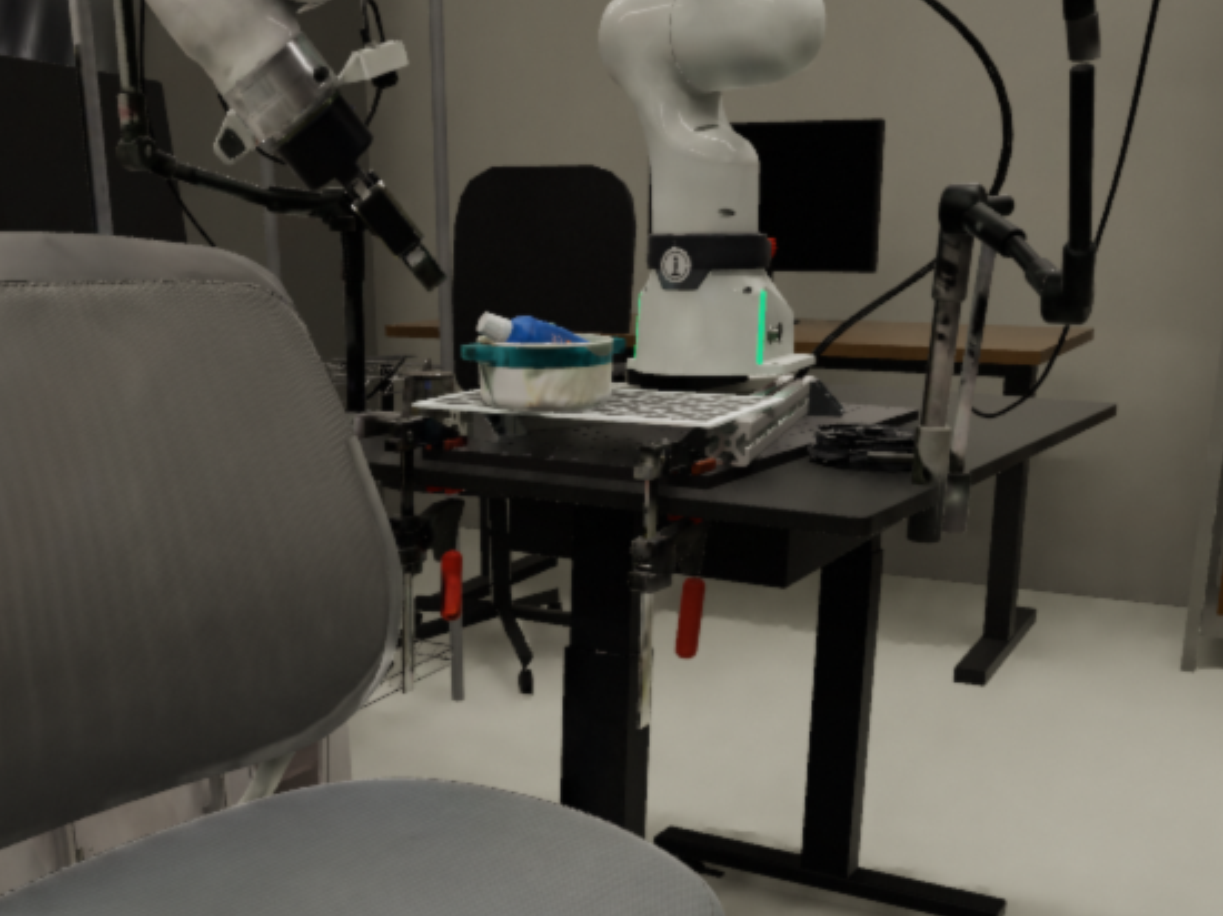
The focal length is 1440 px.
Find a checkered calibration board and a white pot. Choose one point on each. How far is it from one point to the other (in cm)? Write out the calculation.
Checkered calibration board: pixel (710, 414), depth ≈ 128.7 cm
White pot: pixel (523, 372), depth ≈ 127.9 cm
Offset in the image plane ≈ 17.0 cm
Depth offset = 128.7 - 127.9 = 0.8 cm
Straight-line distance = √(offset in the image plane² + depth offset²) = √(17.0² + 0.8²) = 17.0 cm
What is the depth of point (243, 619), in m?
1.172
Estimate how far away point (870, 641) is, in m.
2.084
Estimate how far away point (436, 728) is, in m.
2.958
